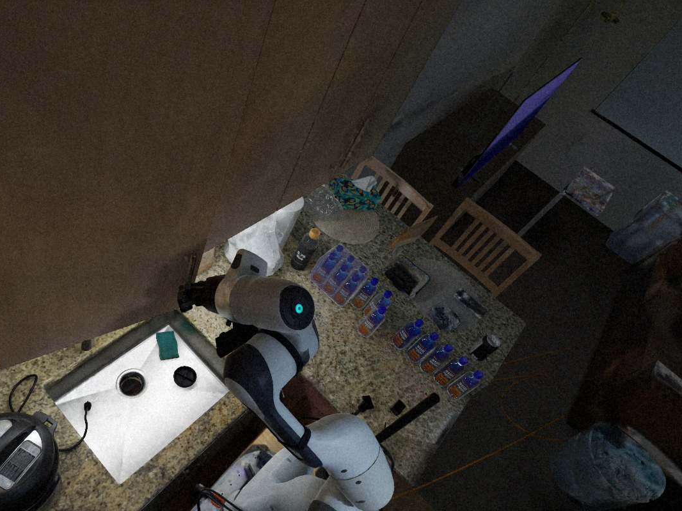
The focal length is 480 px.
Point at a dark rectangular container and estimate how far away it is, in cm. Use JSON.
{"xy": [414, 283], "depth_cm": 202.0}
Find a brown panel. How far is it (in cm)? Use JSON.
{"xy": [396, 93], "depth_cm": 149.7}
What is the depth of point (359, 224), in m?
2.218
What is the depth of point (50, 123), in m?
0.577
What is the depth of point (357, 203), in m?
2.238
